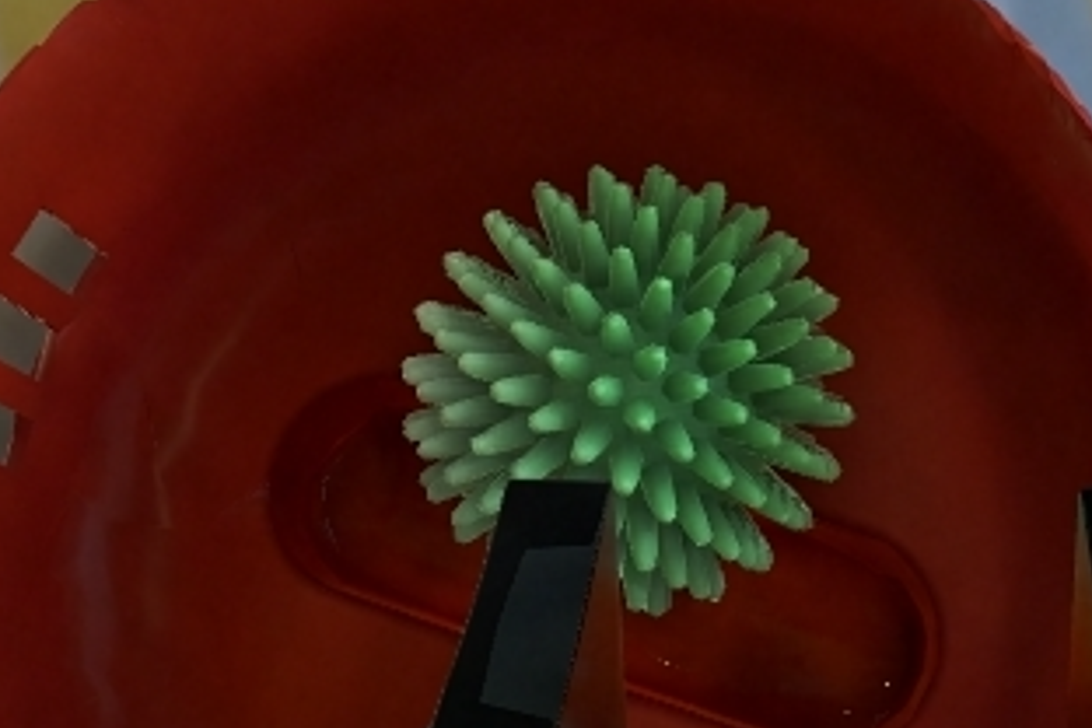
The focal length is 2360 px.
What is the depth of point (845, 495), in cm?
24.9
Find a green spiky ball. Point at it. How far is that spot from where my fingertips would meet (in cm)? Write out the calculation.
Where the fingertips would meet: at (849, 602), depth ~ 16.5 cm
Green spiky ball: at (670, 404), depth ~ 22.0 cm
Ahead = object depth - fingertip depth = 22.0 - 16.5 = 5.5 cm
Right of the fingertips ~ -1.7 cm
Down from the fingertips ~ -1.1 cm
Straight-line distance = sqrt(ahead**2 + right**2 + down**2) = sqrt(5.5**2 + (-1.7)**2 + (-1.1)**2) = 5.9 cm
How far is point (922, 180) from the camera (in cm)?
25.4
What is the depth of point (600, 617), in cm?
15.1
